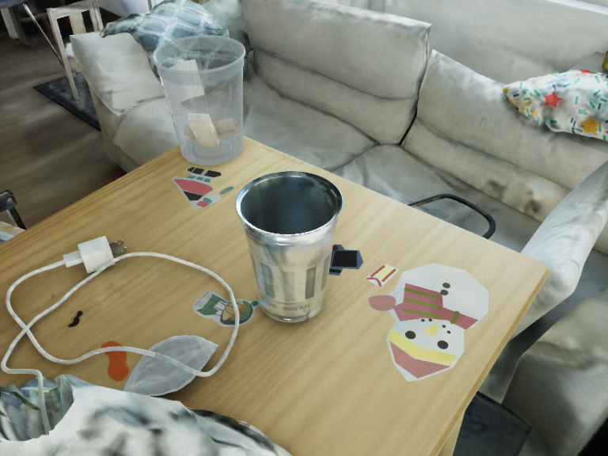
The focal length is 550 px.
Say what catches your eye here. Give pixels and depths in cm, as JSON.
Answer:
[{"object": "clear plastic container", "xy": [203, 104], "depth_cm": 66.3}, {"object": "white power adapter", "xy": [92, 260], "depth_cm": 56.6}, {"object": "star-patterned cushion", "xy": [587, 94], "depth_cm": 144.4}, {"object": "silver metal cup", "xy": [294, 205], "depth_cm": 51.8}, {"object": "white charging cable", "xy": [69, 260], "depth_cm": 56.0}]

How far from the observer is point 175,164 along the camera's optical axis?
0.733m

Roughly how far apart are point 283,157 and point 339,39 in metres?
1.374

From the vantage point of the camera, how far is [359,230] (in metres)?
0.624

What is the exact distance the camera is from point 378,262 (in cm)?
58.4

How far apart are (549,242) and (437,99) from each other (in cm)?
85.8

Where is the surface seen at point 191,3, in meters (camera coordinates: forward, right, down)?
(2.087, -0.431, -0.857)

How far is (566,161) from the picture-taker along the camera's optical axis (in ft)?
4.941

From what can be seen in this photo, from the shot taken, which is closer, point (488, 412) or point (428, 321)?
point (428, 321)

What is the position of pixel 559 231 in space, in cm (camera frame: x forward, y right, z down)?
(105.0, 49.1, 0.7)

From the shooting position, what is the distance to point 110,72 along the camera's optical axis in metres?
2.038

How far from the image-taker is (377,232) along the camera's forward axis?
622 millimetres

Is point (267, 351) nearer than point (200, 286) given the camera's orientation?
Yes

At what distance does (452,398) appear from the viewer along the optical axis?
18.01 inches

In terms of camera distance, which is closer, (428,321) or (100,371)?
(100,371)

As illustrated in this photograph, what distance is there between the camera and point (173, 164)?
0.733 metres

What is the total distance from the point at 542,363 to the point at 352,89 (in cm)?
135.1

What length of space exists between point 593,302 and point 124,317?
91.2 cm
